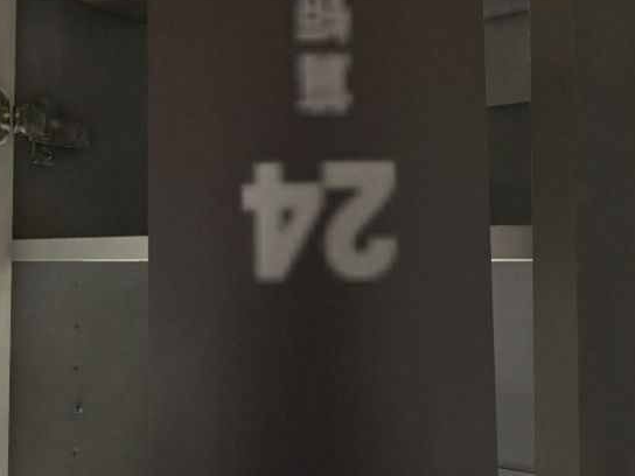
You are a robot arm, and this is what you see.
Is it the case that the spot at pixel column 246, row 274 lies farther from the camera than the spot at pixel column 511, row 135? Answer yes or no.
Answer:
no
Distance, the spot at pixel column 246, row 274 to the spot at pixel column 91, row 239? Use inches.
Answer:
14.3 inches
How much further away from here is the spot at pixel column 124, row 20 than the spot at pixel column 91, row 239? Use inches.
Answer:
6.0 inches
